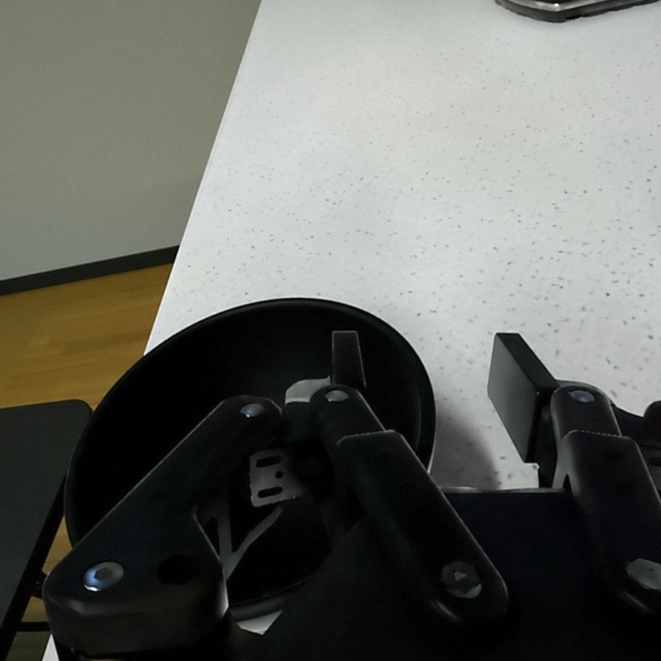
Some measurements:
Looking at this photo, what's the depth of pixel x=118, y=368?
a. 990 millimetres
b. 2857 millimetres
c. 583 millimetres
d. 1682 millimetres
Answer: d
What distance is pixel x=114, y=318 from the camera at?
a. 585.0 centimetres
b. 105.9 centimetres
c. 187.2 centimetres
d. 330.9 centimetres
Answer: c
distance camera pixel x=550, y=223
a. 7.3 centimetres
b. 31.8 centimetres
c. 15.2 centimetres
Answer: b
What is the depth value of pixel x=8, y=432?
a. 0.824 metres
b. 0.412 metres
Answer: b
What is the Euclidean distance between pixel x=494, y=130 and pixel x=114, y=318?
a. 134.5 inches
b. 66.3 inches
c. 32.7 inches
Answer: b
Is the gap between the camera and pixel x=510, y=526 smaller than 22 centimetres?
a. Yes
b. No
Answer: a
